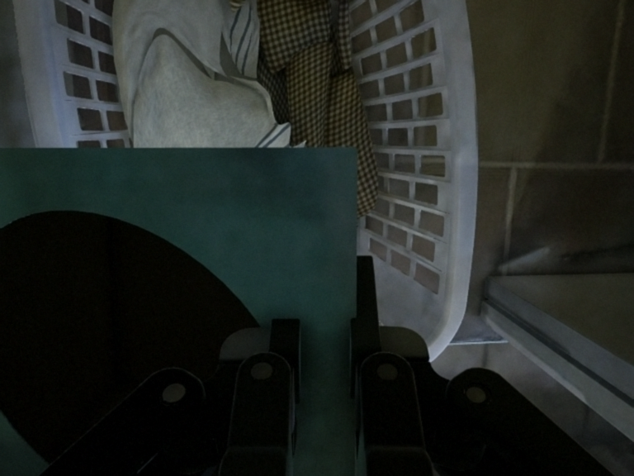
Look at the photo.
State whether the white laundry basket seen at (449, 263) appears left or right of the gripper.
Right.
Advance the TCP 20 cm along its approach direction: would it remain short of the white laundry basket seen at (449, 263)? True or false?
True.
